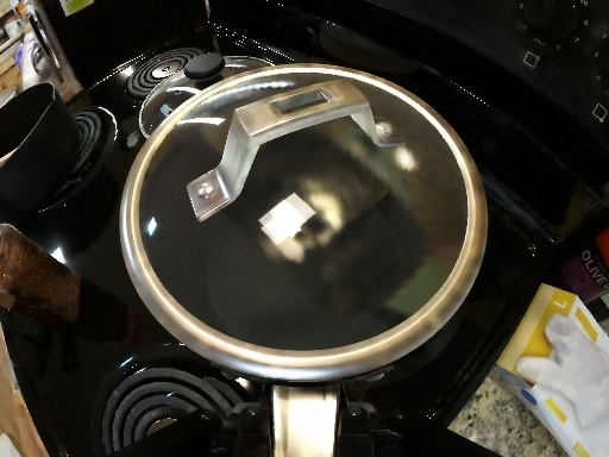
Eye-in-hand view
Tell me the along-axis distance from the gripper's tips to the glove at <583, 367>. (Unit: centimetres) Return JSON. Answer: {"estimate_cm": 5.0}
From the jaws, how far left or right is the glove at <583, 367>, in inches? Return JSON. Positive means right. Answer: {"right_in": 11.3}
